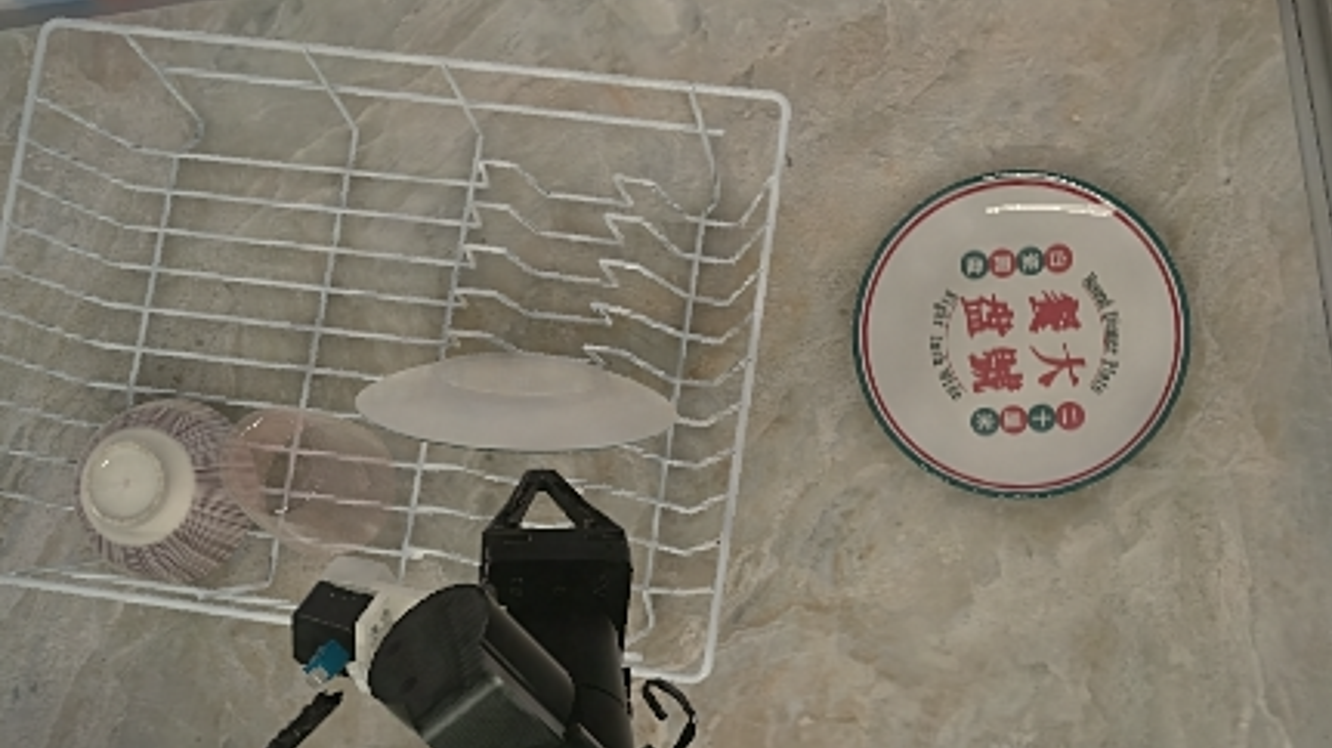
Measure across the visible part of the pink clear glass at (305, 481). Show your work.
Real span ~ 7.5 cm
Edge pixels: (278, 537), (338, 417)
Span in the image = sqrt((338 - 278)**2 + (537 - 417)**2) = 134 px
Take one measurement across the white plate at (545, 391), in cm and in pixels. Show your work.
Real span ~ 17.4 cm
Edge pixels: (356, 403), (670, 403)
Span in the image = 670 - 356 = 314 px
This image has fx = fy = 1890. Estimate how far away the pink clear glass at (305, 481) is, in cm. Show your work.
Distance from the camera = focal length * real span / span in the image = 1890 * 7.5 / 134 = 105.8 cm
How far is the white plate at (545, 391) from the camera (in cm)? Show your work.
Distance from the camera = focal length * real span / span in the image = 1890 * 17.4 / 314 = 104.7 cm
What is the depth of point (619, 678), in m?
0.83
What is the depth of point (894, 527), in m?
1.12
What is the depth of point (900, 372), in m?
1.12
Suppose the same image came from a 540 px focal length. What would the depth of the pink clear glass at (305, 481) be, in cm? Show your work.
Distance from the camera = focal length * real span / span in the image = 540 * 7.5 / 134 = 30.2 cm
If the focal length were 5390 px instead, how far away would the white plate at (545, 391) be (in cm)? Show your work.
Distance from the camera = focal length * real span / span in the image = 5390 * 17.4 / 314 = 298.7 cm
